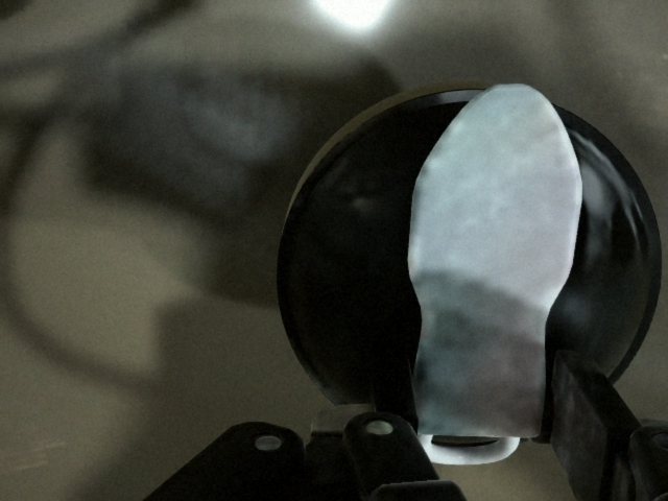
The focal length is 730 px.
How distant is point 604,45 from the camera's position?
0.252 metres

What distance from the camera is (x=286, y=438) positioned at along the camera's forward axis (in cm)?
11.6

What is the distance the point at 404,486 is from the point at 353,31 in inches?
7.26

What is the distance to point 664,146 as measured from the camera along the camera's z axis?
0.262 meters

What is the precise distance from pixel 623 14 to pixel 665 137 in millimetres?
46

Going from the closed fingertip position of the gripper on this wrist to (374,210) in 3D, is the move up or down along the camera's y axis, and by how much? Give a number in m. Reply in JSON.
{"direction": "up", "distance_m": 0.040}

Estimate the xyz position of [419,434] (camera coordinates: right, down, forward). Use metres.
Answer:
(0.019, 0.041, 0.164)

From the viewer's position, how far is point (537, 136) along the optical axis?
0.465 feet

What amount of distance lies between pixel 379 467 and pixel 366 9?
0.586ft

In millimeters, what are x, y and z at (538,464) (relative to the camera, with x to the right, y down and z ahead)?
(82, 87, 294)

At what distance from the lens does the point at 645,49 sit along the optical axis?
0.253 m

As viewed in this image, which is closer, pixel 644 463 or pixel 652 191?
pixel 644 463

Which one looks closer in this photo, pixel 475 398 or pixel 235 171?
pixel 475 398

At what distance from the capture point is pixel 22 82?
0.248 m

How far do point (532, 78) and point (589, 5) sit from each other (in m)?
0.030

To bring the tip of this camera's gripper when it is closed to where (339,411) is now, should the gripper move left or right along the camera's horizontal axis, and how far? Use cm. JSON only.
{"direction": "left", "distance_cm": 3.1}

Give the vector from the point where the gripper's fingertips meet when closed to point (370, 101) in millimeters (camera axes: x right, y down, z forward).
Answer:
(-20, -83, 87)

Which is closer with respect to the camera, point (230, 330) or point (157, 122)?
point (157, 122)

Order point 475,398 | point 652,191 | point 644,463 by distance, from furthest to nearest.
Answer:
1. point 652,191
2. point 475,398
3. point 644,463

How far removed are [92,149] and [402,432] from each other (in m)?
0.179

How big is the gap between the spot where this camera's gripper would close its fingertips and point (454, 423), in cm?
1.2

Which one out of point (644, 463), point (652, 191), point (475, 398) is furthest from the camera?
point (652, 191)

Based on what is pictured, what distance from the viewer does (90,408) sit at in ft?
0.921

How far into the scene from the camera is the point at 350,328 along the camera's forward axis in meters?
0.171

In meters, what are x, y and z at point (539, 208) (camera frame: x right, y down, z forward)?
(0.041, -0.008, 0.146)

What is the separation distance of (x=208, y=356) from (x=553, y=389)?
0.493 ft

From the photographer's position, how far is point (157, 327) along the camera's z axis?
27.3 centimetres
